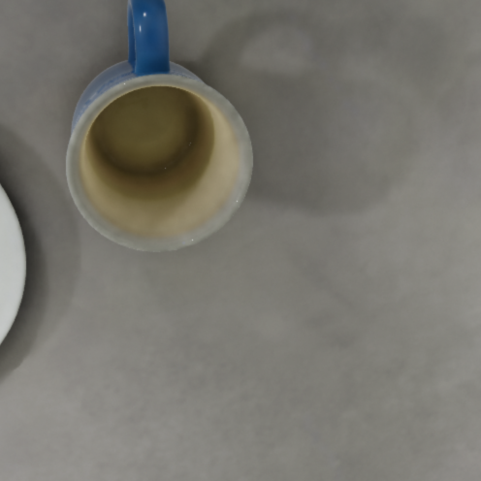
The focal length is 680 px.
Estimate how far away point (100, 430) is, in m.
0.335
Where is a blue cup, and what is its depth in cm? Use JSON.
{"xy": [123, 158], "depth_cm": 28.5}
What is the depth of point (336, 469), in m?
0.380
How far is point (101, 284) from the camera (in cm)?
31.0
